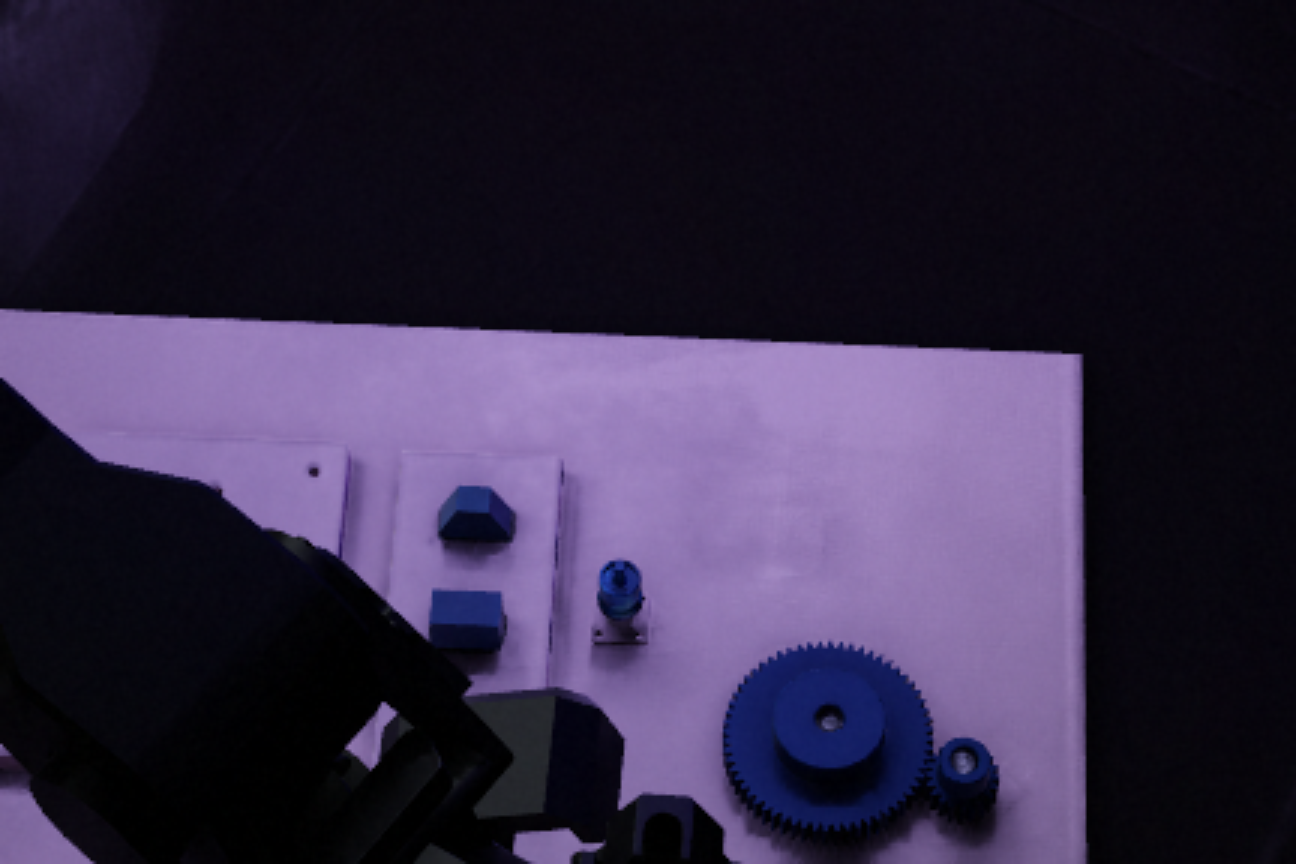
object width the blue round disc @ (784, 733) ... 6cm
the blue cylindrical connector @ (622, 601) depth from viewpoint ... 114cm
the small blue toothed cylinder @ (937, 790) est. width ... 2cm
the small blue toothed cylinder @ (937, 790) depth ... 113cm
